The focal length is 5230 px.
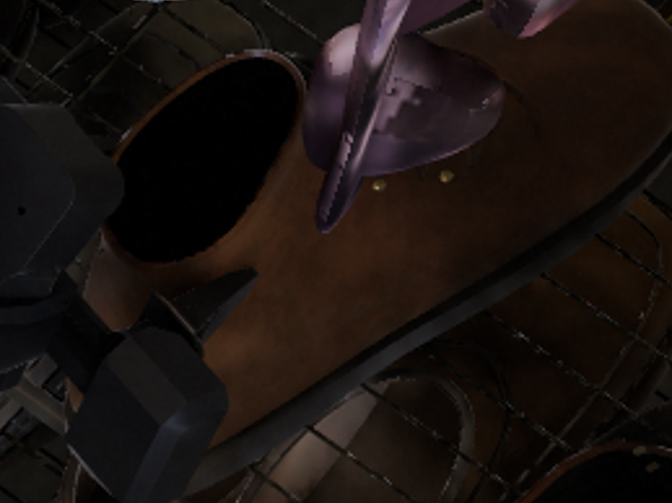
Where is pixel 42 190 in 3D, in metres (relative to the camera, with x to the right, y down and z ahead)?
(-0.101, -0.021, 1.813)

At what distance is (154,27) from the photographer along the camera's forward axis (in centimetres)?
231.6

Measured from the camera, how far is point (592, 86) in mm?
2076

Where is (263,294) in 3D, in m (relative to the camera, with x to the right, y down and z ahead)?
(-0.027, 0.016, 1.948)

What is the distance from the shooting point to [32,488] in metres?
2.626

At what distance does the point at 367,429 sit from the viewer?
2.241 metres

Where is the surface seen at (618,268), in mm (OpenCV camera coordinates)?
(122, 7, 2248)

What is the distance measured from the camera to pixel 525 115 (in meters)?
2.059

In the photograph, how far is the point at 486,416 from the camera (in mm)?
2193

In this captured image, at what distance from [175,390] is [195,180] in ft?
0.647

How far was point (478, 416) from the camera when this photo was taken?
219.1 cm

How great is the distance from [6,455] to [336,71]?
0.851m

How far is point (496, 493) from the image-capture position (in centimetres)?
219.6

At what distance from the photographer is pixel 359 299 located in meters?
2.001
